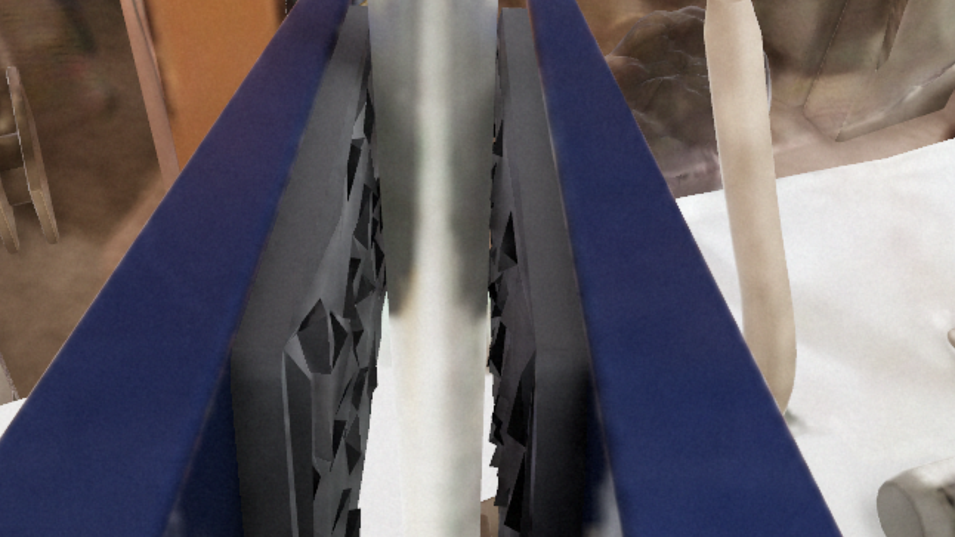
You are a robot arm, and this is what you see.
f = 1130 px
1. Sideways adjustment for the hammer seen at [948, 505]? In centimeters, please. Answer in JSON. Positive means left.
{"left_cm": -15.2}
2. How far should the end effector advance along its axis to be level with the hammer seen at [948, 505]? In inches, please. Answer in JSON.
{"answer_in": 7.4}
